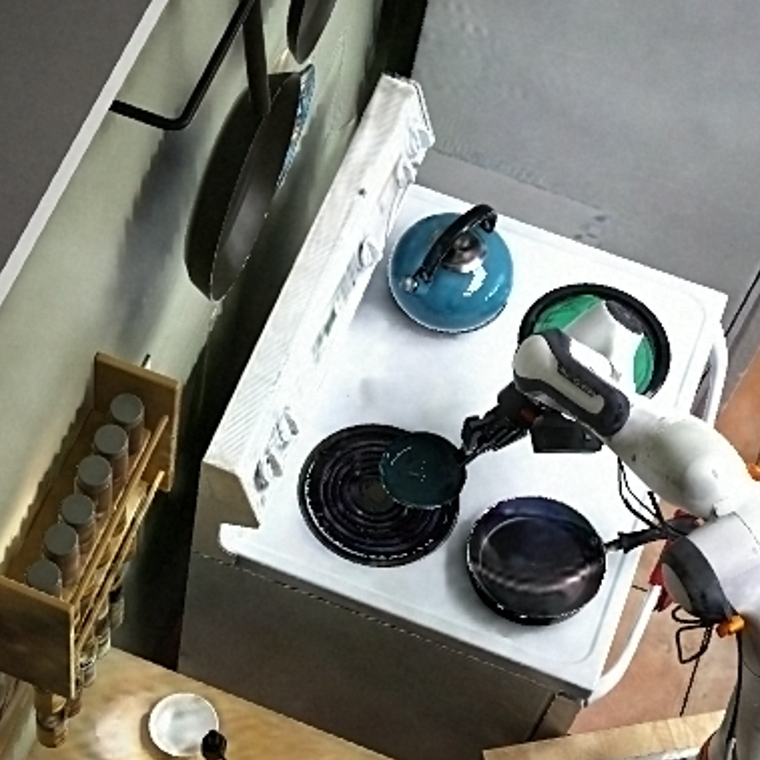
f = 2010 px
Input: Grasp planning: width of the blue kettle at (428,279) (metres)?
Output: 0.20
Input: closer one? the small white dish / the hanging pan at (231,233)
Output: hanging pan
